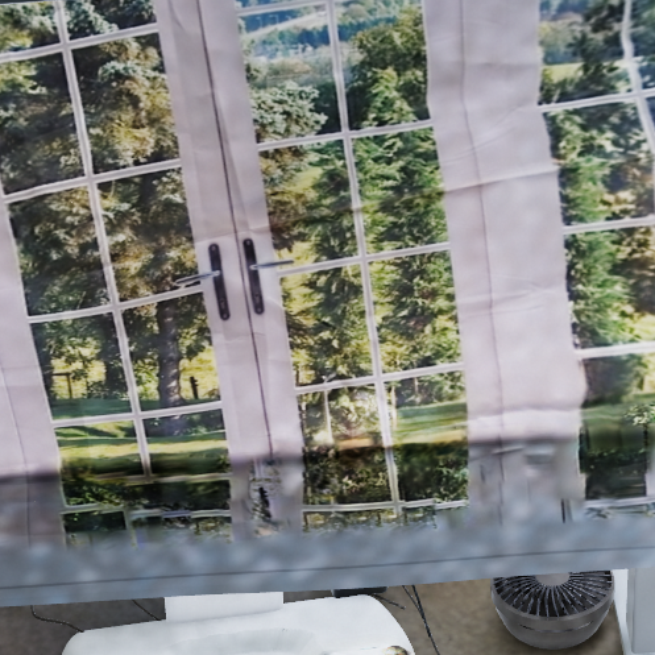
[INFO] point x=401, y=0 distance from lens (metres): 4.0
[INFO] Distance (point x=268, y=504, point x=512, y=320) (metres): 0.4
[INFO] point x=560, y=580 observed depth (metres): 5.2
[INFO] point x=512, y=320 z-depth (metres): 4.3
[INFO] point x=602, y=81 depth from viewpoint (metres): 4.0
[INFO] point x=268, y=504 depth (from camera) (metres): 4.4
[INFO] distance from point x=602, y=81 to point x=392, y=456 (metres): 0.7
